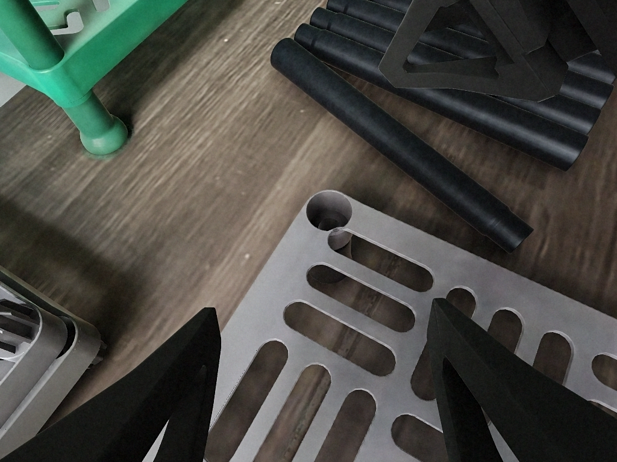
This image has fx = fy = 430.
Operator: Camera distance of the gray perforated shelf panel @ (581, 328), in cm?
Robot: About 16.9 centimeters
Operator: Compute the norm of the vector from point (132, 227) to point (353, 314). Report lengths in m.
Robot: About 0.164 meters
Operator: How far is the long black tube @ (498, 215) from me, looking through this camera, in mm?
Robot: About 238 millimeters
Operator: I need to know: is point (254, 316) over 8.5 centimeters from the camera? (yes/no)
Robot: Yes
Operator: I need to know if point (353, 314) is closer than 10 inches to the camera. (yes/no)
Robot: Yes
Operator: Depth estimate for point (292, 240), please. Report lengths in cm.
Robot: About 19.2 centimeters
